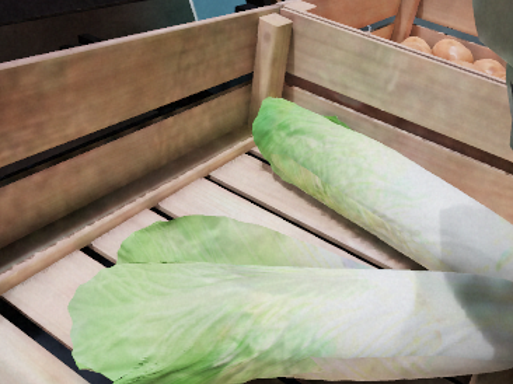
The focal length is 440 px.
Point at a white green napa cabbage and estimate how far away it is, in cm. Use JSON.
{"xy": [212, 316], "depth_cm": 24.4}
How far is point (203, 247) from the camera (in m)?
0.326
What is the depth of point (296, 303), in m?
0.256
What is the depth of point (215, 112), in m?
0.470
